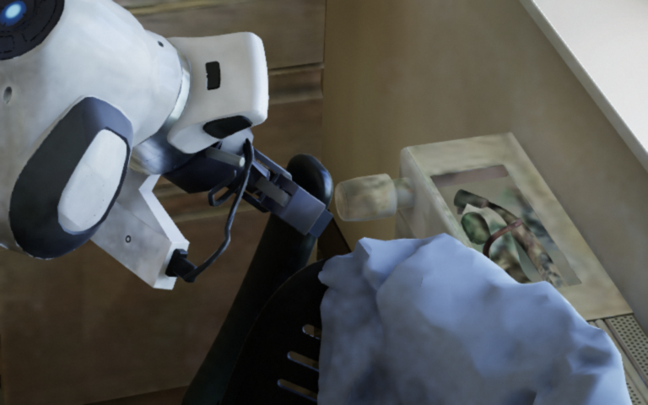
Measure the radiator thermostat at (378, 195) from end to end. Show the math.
True size ≈ 7.8 cm
Edge pixels: (335, 202), (414, 191)
Apparent size = sqrt((414 - 335)^2 + (202 - 191)^2) = 80 px
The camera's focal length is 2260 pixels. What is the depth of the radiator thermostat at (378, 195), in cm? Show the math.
Depth = focal length * true size / apparent size = 2260 * 7.8 / 80 = 220.3 cm
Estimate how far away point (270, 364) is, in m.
1.720
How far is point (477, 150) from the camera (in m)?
2.266
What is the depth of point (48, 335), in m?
2.643
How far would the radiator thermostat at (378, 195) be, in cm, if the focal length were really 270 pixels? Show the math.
Depth = focal length * true size / apparent size = 270 * 7.8 / 80 = 26.3 cm
